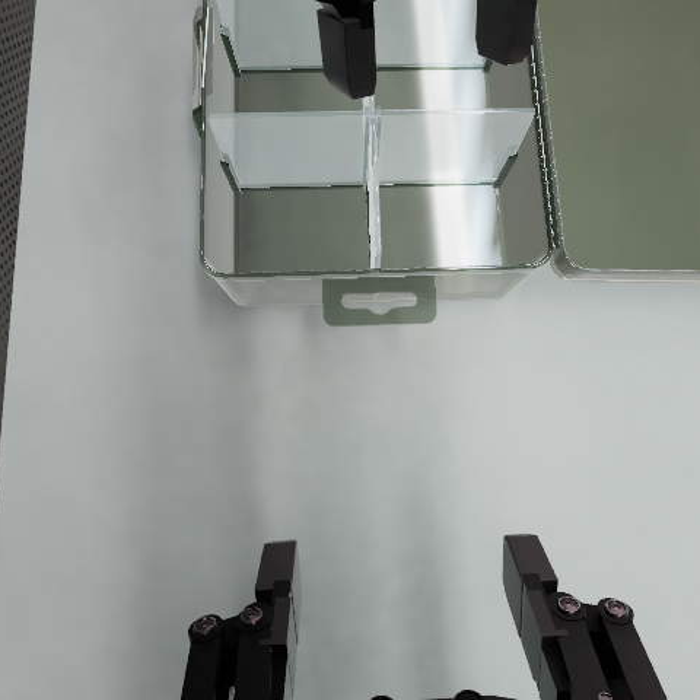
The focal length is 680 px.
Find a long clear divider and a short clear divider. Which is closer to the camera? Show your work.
Long clear divider: at (409, 156), depth ~ 25.6 cm
Short clear divider: at (376, 254), depth ~ 21.8 cm
Comparison: 21.8 < 25.6
Closer to the camera: short clear divider
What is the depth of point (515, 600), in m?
0.166
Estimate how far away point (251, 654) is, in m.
0.138
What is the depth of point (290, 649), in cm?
14.6
